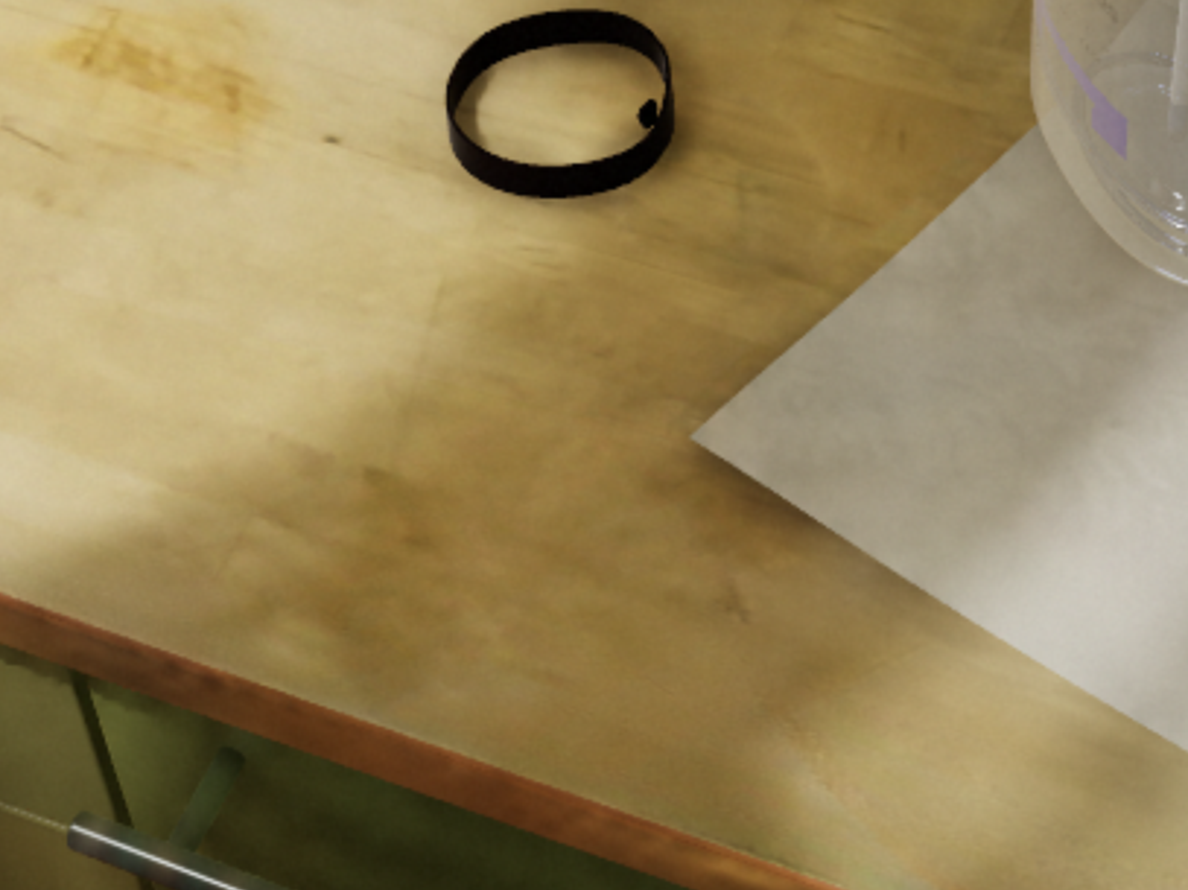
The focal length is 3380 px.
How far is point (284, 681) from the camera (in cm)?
80.1
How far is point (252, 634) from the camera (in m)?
0.81
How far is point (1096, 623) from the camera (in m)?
0.79
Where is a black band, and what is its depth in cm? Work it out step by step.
Position in the image: (658, 144)
Edge pixels: (446, 103), (673, 103)
Size in the image = 673 - 446 = 227 px
Real size ≈ 6.3 cm
Depth = focal length · real size / size in the image = 3380 · 6.3 / 227 = 93.8 cm
